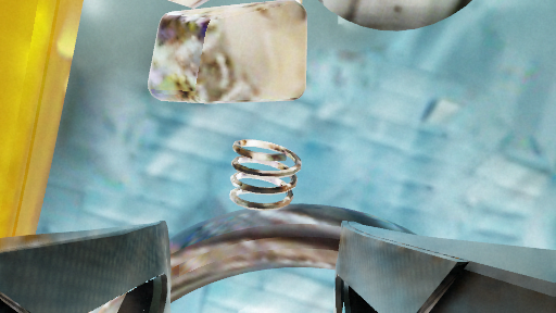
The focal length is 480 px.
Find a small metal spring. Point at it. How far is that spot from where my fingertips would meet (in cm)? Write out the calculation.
Where the fingertips would meet: pixel (250, 253), depth ~ 9.6 cm
Small metal spring: pixel (247, 171), depth ~ 13.4 cm
Forward = object depth - fingertip depth = 13.4 - 9.6 = 3.8 cm
Right of the fingertips ~ -0.3 cm
Down from the fingertips ~ -1.5 cm
Distance = sqrt(forward**2 + right**2 + down**2) = sqrt(3.8**2 + (-0.3)**2 + (-1.5)**2) = 4.1 cm
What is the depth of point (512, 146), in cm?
15.6
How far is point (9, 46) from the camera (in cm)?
11.5
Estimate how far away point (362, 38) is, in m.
0.148
